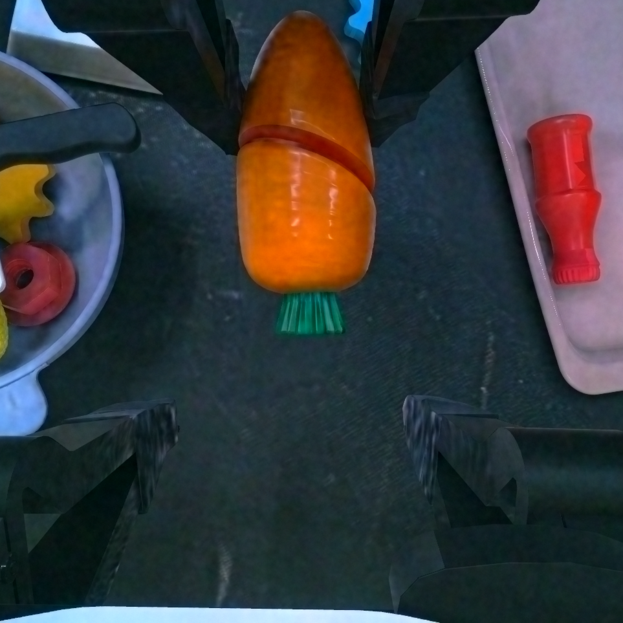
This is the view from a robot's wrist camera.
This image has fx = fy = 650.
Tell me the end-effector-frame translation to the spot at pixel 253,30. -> Left by 2 centimetres; up by 13 centimetres; forward by 14 centimetres
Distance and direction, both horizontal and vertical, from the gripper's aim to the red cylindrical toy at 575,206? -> Right by 12 centimetres; up by 5 centimetres
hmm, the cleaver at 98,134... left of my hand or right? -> Left
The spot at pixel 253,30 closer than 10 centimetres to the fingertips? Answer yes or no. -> No
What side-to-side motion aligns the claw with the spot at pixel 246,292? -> Left by 2 centimetres
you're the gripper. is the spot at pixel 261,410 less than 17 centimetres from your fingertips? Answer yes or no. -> Yes
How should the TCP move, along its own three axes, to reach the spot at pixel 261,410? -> Left by 2 centimetres; down by 4 centimetres; forward by 9 centimetres
